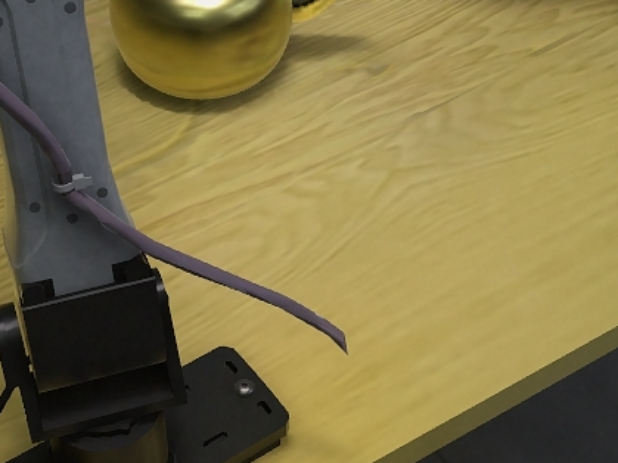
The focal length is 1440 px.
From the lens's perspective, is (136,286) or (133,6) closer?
(136,286)

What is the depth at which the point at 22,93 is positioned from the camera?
25.00 inches

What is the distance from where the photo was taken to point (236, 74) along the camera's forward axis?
3.273 ft

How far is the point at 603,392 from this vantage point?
1773 millimetres

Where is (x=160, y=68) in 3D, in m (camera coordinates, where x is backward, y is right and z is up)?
(-0.992, -0.103, 0.113)

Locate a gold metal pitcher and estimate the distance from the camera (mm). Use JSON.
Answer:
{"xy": [173, 62], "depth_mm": 983}

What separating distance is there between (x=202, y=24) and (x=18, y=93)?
346 millimetres

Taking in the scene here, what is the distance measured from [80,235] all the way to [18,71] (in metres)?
0.09

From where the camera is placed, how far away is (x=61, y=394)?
741 mm

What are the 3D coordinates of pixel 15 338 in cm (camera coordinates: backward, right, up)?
(-71.0, -14.5, -5.3)

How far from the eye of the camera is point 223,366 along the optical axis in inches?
33.26

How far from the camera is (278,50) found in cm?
101.4

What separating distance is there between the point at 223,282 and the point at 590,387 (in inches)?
44.79

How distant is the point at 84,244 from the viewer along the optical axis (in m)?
0.68

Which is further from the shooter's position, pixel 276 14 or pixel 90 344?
pixel 276 14

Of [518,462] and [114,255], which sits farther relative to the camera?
[518,462]

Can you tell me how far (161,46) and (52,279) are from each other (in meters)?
0.33

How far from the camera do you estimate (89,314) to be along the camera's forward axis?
69.7 centimetres
